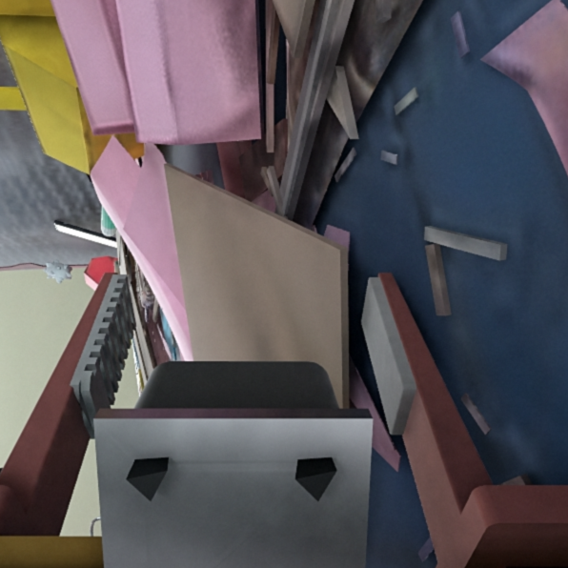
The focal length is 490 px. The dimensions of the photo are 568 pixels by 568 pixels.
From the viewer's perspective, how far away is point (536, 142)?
97 mm

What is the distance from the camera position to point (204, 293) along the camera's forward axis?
0.268 m

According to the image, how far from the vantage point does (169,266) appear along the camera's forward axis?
0.339 metres

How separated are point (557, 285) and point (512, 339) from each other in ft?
0.057

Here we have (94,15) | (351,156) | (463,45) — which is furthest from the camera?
(94,15)

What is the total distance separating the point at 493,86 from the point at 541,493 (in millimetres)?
79

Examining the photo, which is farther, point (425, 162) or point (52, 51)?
point (52, 51)

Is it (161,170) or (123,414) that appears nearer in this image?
(123,414)

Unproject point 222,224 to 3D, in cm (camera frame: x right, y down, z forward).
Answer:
(-2.8, -2.7, 21.5)

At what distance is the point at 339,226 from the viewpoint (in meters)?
0.174

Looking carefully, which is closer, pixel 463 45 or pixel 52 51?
pixel 463 45

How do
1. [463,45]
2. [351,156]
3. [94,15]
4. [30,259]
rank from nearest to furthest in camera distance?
[463,45], [351,156], [94,15], [30,259]

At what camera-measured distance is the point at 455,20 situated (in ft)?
0.354

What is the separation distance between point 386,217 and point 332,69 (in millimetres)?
46

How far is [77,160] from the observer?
0.472 m

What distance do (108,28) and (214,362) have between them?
22.1 cm

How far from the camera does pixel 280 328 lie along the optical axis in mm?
190

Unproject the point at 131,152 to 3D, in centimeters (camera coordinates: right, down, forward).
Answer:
(-15.8, -13.6, 49.1)

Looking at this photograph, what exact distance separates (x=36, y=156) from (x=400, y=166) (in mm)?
714

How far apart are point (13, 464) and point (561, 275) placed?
0.111 metres

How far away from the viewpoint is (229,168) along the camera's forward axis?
0.285m

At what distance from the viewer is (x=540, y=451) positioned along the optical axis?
10.9 cm

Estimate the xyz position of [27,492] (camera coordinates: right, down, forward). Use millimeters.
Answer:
(-46, 38, 88)
